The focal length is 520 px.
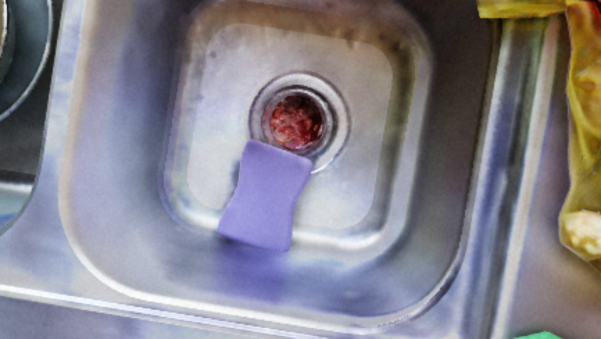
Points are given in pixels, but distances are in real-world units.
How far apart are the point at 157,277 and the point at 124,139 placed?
12.6 cm

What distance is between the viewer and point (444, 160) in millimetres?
435

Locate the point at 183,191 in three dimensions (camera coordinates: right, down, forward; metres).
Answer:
(-0.122, 0.023, 0.551)

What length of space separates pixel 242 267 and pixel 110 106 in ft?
0.582

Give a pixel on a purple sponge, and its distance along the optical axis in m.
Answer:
(249, 214), 0.526 m

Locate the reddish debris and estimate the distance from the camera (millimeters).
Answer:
(294,118), 548 millimeters

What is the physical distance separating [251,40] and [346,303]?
0.286 m

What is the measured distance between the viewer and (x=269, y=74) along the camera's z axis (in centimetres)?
55.0

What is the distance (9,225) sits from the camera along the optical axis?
391mm

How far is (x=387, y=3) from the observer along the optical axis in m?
0.500

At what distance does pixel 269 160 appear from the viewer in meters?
0.524

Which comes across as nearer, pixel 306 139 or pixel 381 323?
pixel 381 323

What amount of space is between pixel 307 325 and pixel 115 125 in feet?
0.750

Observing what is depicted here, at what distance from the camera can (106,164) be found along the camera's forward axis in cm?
43.9

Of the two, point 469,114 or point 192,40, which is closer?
point 469,114

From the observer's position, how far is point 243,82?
0.550m

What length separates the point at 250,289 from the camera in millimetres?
423

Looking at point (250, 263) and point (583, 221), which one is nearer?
point (583, 221)

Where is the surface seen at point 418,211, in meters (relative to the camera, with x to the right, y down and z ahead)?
(0.108, 0.039, 0.478)
